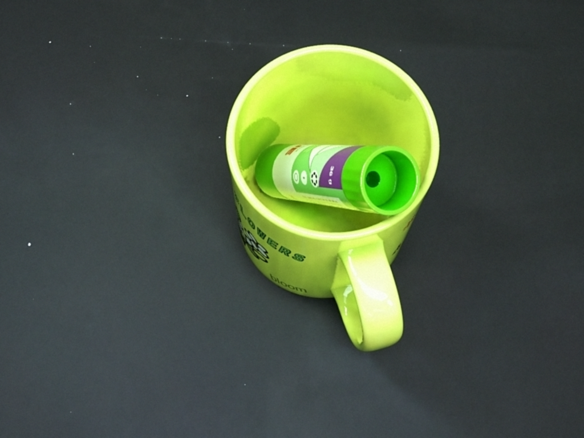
**Question:** Which is closer: the green glue stick at 370,168, the surface at 92,198?
**Answer:** green glue stick at 370,168

**Question:** Distance from the surface at 92,198 to the green glue stick at 370,168 in millimeters?
**Answer:** 164

**Question:** What's the straight distance from the surface at 217,396 over to the surface at 220,344 in millimeters?
**Answer:** 25

**Question:** between the surface at 248,97 and the surface at 366,224 which is further from camera
**Answer:** surface at 366,224

**Question:** Is the camera more than 830 mm away from the surface at 220,344?
**Answer:** No

**Question:** What's the depth of the surface at 170,325 in this frame in millimeters?
**Answer:** 413

